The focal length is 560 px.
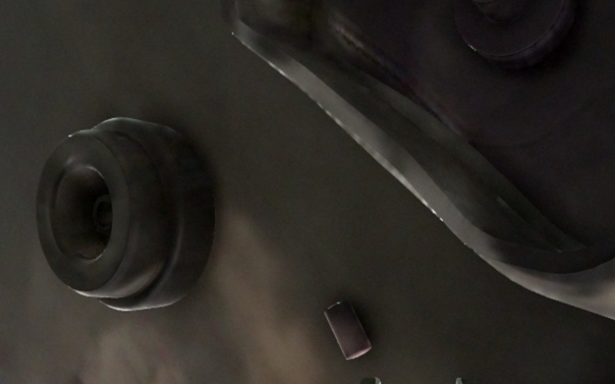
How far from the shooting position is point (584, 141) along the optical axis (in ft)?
0.684

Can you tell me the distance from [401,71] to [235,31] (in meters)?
0.080

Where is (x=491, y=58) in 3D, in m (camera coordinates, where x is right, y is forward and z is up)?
(0.074, 0.222, 0.052)

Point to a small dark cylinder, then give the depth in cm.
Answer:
(348,322), 26.5 cm

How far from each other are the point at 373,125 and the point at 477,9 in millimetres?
76

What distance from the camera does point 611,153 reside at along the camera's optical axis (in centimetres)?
20.2

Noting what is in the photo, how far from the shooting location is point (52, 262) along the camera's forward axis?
1.145 feet

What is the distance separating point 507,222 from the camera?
0.657 feet

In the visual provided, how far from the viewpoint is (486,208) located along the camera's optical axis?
7.94 inches

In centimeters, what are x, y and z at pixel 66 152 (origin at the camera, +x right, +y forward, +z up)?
(-12.9, 34.4, 1.9)

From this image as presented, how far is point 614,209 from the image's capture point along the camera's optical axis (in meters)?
0.199

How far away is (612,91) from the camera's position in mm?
204

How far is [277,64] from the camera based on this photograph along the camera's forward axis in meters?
0.205
